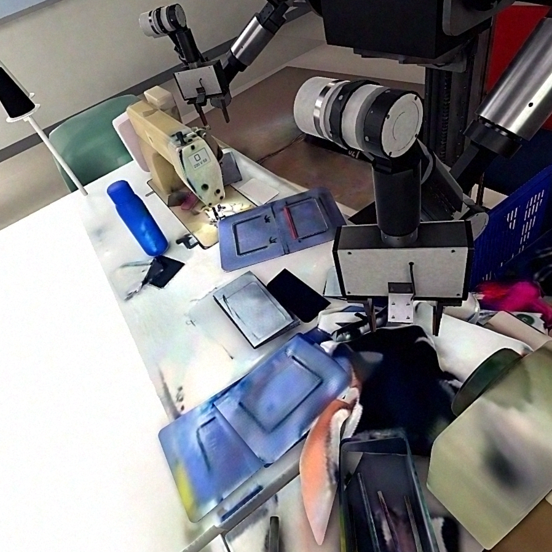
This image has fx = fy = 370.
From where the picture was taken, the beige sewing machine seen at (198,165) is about 32 in away.
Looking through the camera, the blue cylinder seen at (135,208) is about 33 in away.
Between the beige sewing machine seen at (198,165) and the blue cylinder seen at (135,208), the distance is 7 in.
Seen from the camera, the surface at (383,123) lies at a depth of 12 in.
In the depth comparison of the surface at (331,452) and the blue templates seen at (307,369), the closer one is the surface at (331,452).
